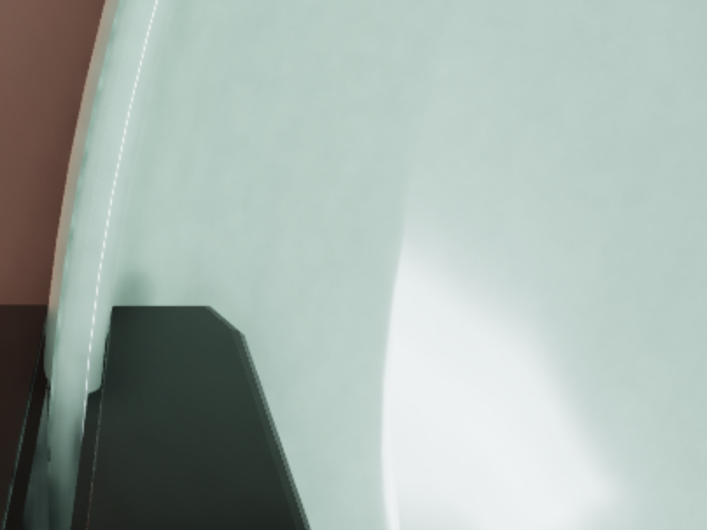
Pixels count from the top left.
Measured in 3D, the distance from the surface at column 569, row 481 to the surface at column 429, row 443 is 0.012 m.
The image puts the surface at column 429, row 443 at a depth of 0.128 m.
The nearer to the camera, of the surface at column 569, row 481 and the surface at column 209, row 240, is the surface at column 209, row 240.
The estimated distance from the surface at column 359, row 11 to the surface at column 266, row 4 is 0.008 m.
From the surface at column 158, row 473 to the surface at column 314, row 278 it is 0.039 m.
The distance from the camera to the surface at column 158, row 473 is 0.083 m.
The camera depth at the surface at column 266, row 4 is 0.110 m.
